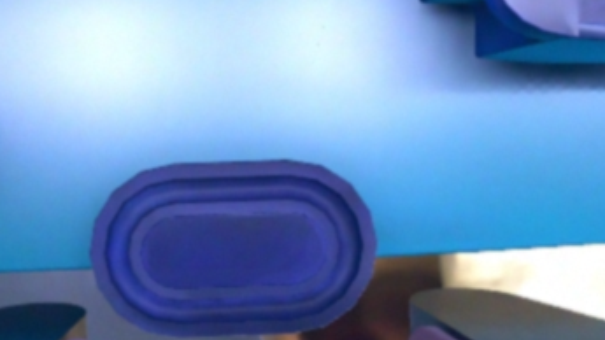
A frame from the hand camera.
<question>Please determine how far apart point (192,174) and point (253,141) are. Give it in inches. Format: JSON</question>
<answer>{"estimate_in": 0.5}</answer>
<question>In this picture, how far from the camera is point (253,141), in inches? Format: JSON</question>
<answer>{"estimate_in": 4.6}</answer>
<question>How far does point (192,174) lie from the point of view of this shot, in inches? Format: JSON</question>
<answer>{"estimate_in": 4.4}</answer>
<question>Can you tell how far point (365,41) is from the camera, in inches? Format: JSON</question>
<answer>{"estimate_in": 4.7}</answer>
